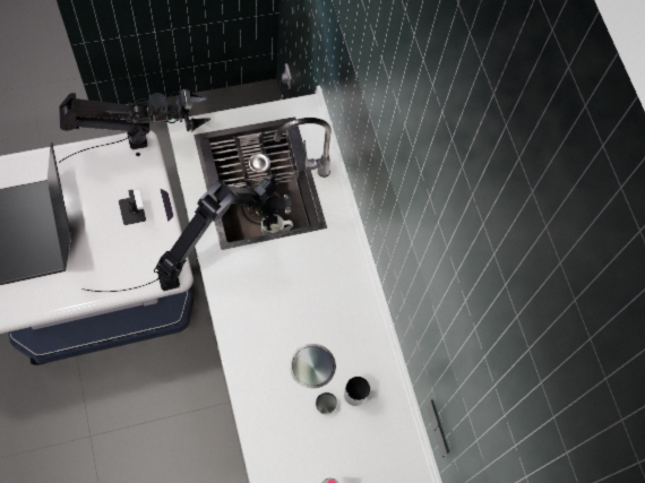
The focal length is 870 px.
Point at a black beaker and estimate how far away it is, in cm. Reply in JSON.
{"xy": [355, 386], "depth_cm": 305.9}
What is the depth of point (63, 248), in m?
3.070
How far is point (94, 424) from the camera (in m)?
3.731
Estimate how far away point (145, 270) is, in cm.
319.0
